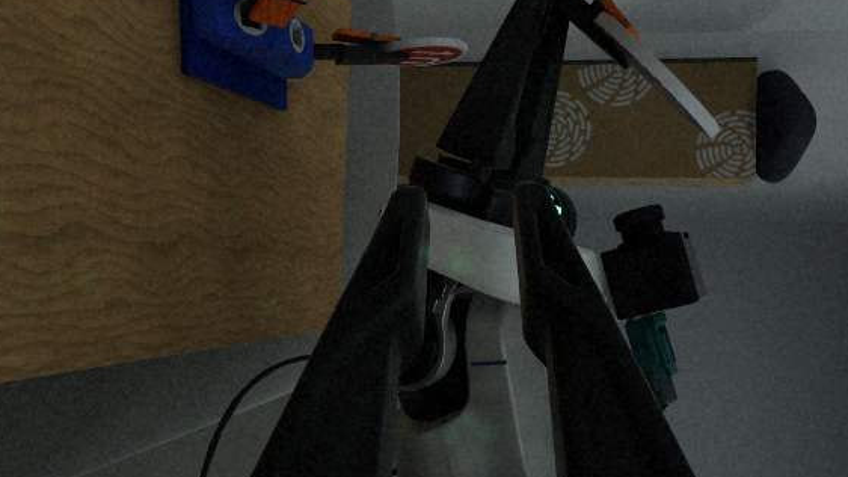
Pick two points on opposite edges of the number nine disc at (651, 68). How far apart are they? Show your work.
Physical size ≈ 5.9 cm
Opposite edges: (599, 16), (716, 133)
Apparent size = √((716 - 599)² + (133 - 16)²) = 165 px
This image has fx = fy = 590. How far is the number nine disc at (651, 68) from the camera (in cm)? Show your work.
Depth = focal length · physical size / apparent size = 590 · 5.9 / 165 = 21.1 cm
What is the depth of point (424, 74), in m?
1.37
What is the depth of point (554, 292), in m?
0.07
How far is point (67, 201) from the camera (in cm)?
21.7
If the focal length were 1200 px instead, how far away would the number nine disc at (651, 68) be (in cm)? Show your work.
Depth = focal length · physical size / apparent size = 1200 · 5.9 / 165 = 42.9 cm
